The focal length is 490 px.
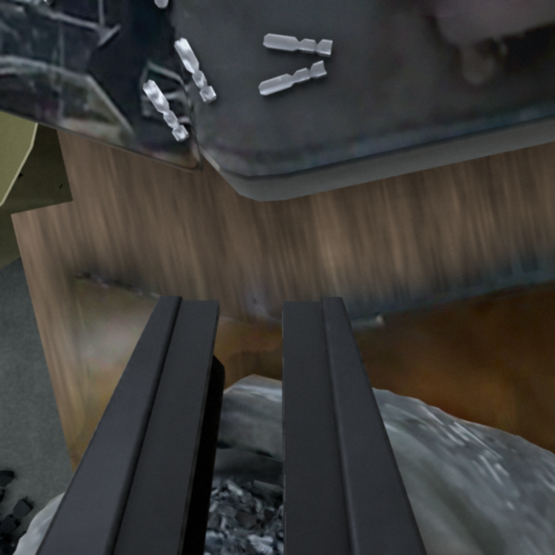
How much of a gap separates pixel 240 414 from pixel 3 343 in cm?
94.7

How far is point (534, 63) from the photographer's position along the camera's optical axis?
0.392 ft

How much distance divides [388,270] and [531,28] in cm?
9.1

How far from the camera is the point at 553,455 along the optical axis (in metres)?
0.17

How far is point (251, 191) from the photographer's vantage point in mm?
149

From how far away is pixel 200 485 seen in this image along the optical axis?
0.271 feet

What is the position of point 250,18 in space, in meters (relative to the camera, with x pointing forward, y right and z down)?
(0.120, -0.007, -0.064)

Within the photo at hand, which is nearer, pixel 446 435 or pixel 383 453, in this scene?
pixel 383 453

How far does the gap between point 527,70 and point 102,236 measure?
150 mm

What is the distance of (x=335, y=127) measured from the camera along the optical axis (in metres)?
0.12

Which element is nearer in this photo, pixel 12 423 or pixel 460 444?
pixel 460 444

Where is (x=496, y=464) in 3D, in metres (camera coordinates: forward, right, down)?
(0.141, 0.063, 0.054)

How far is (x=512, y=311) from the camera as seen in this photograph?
0.612 feet

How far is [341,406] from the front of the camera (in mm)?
75

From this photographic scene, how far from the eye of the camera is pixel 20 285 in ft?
2.97

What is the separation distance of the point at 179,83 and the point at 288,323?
0.225ft

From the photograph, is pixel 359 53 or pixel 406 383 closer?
pixel 359 53
